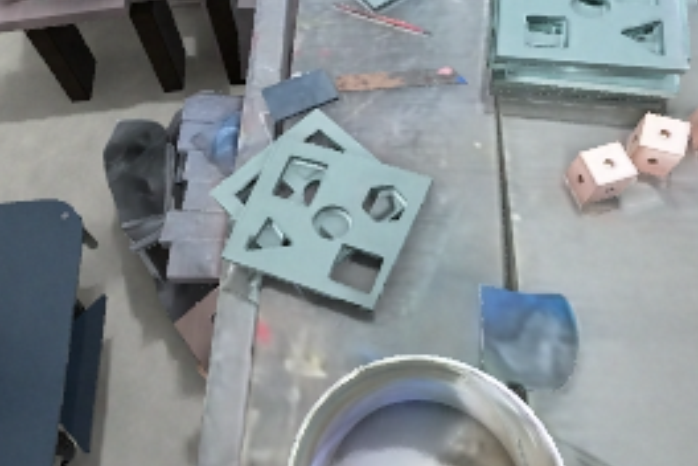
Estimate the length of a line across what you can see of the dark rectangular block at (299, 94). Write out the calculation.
Actual size ≈ 5.9 cm
Endpoints: (267, 106), (330, 83)
Size in the image = √((330 - 267)² + (106 - 83)²) = 67 px
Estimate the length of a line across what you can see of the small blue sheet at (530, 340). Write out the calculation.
Actual size ≈ 6.7 cm
Endpoints: (530, 293), (530, 391)
Size in the image = 391 - 293 = 98 px
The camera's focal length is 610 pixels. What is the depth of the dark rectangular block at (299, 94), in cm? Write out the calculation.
Depth = focal length · actual size / size in the image = 610 · 5.9 / 67 = 53.7 cm
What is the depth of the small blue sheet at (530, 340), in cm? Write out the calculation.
Depth = focal length · actual size / size in the image = 610 · 6.7 / 98 = 41.7 cm
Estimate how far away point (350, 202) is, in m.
0.464
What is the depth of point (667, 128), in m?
0.438
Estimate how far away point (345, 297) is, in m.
0.430
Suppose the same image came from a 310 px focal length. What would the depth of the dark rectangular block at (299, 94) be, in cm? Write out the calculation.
Depth = focal length · actual size / size in the image = 310 · 5.9 / 67 = 27.3 cm
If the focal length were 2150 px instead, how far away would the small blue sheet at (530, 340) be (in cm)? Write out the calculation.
Depth = focal length · actual size / size in the image = 2150 · 6.7 / 98 = 147.0 cm
